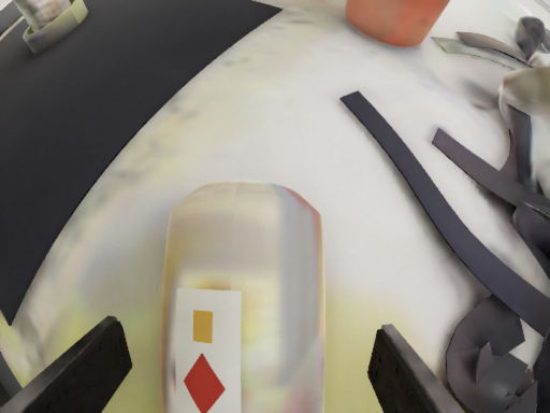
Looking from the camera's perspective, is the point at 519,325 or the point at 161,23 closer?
the point at 519,325

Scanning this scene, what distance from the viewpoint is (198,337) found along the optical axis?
0.066 meters

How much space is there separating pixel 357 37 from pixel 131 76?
0.656ft

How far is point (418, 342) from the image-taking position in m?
0.119

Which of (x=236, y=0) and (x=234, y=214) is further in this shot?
(x=236, y=0)

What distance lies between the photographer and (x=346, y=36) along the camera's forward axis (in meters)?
0.202

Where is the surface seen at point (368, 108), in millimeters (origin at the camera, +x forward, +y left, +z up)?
(166, -64, 67)

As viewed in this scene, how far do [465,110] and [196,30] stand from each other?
0.812 feet

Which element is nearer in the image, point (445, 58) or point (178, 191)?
point (178, 191)

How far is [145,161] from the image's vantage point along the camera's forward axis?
0.156 m

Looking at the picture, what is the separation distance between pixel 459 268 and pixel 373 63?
0.167 m

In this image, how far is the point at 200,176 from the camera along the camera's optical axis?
0.499 feet

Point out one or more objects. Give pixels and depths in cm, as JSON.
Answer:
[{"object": "thin curved scrap", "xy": [445, 44], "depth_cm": 20.5}, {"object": "tape roll", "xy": [75, 15], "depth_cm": 22.0}, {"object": "glue bottle", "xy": [266, 292], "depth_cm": 7.2}]

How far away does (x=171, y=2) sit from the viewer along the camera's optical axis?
22.8 centimetres

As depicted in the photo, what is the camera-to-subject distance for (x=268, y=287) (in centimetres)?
7.2

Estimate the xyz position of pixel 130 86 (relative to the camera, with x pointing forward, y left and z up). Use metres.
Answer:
(0.178, 0.116, 0.096)

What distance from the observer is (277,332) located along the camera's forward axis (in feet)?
0.226

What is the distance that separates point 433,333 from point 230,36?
0.865ft
